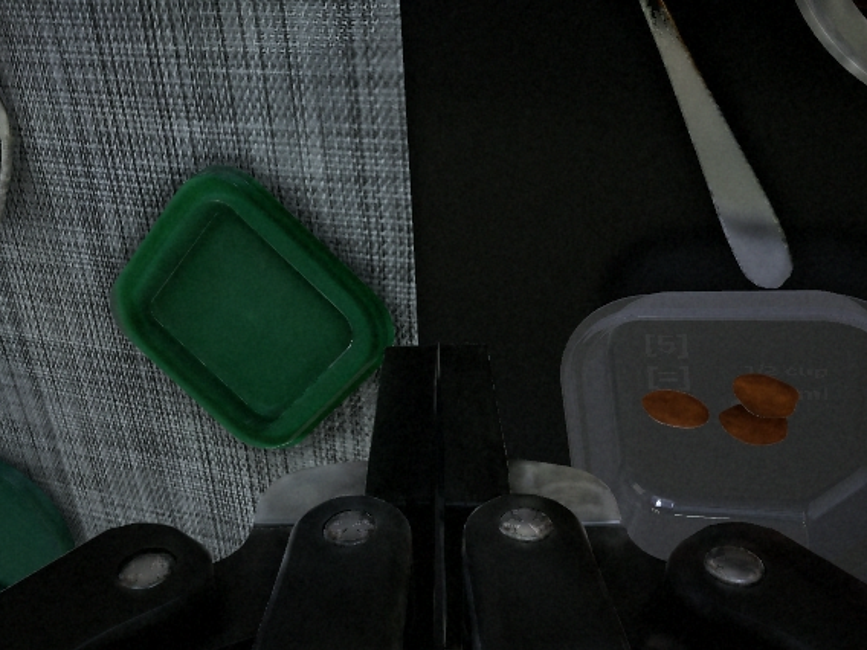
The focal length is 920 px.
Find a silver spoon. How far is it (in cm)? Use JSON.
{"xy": [763, 252], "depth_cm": 24.7}
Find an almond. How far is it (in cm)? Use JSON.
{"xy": [768, 395], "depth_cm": 26.0}
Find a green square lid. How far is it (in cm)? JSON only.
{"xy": [278, 351], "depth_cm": 32.1}
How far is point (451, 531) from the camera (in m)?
0.096
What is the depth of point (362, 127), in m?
0.274
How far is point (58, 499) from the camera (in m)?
0.411
